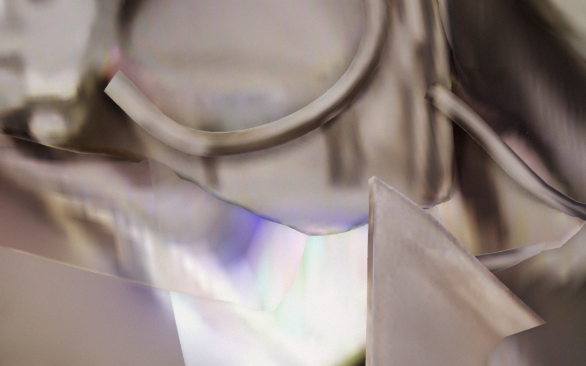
Tell me which of the grey-brown triangular shard at (406, 295) and the point at (213, 115) sits nearer to the lens.
grey-brown triangular shard at (406, 295)

Distance of the grey-brown triangular shard at (406, 295) relative to the point at (389, 162) in inches?
2.4

What is the distance between the camera and the point at (380, 168) in inches?
17.6

please estimate depth for the point at (446, 262)
Measure in inches.
15.6

depth of the point at (389, 162)
Measure in inches.
17.5

Say how far the point at (352, 3) is from the point at (380, 168). Measure in inches.
1.8

Depth of the point at (352, 3) from the viewer in inches?
18.0

